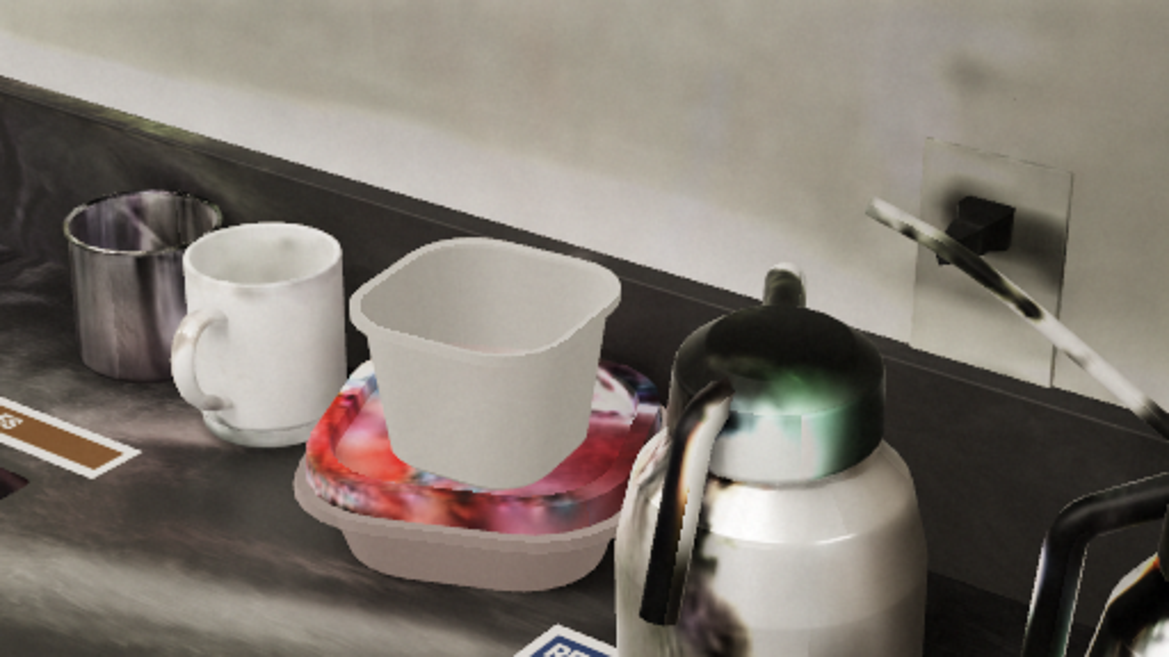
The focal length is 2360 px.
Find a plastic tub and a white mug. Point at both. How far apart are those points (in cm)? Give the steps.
Plastic tub: pixel (501, 336), depth ~ 111.5 cm
White mug: pixel (245, 293), depth ~ 114.5 cm
Difference across the image ~ 12.7 cm
Depth difference = 114.5 - 111.5 = 3.0 cm
Straight-line distance = sqrt(difference across the image**2 + depth difference**2) = sqrt(12.7**2 + 3.0**2) = 13.0 cm
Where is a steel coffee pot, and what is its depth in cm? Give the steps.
Location: (702, 546)
Opposite edges: (637, 459), (901, 459)
Apparent size = 901 - 637 = 264 px
True size ~ 10.5 cm
Distance from the camera = focal length * true size / apparent size = 2360 * 10.5 / 264 = 93.9 cm
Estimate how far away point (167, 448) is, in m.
1.187
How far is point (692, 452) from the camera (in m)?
0.881
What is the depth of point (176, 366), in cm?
113.7
